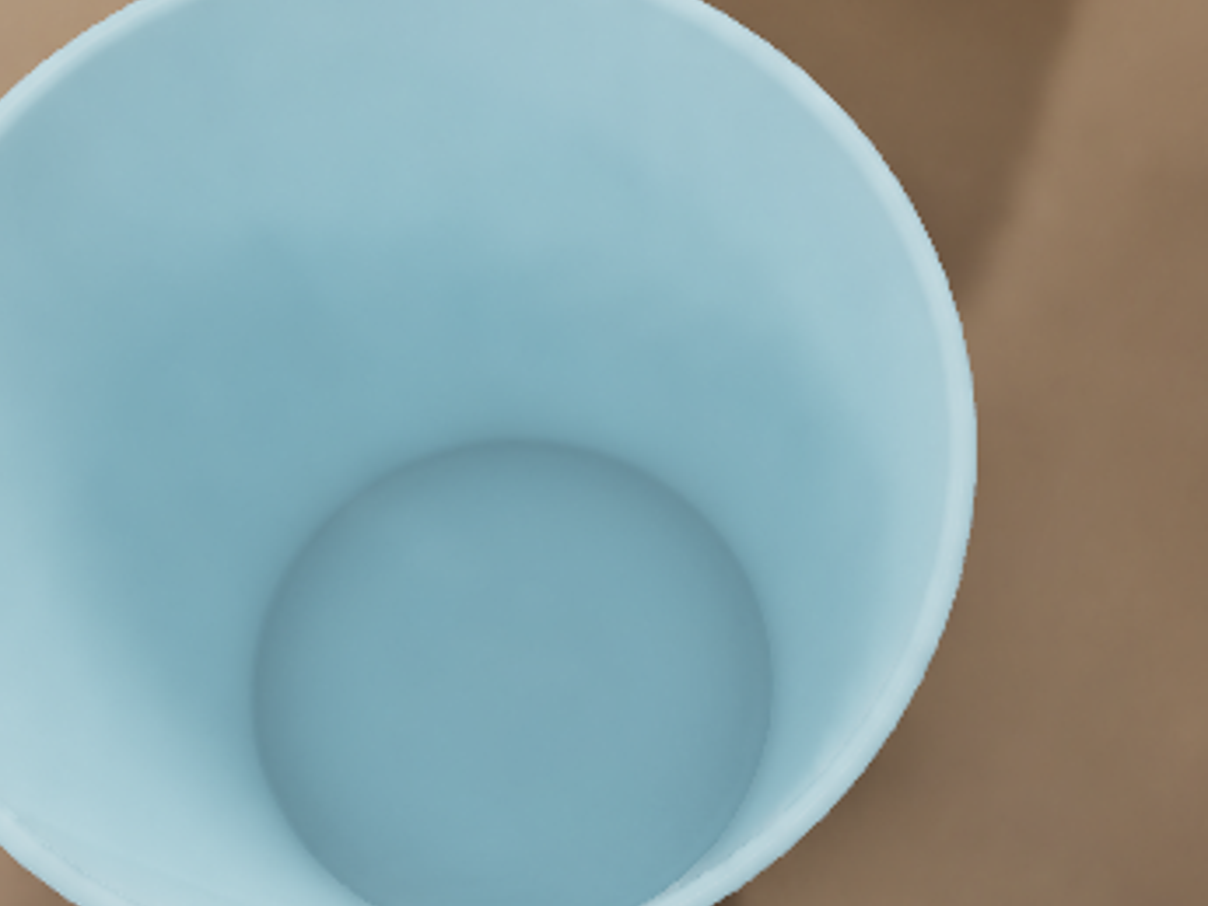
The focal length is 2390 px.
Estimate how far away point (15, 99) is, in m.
0.161
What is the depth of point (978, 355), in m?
0.253
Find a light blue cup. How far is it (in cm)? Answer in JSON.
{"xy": [407, 561], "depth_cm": 23.7}
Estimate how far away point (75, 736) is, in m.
0.178
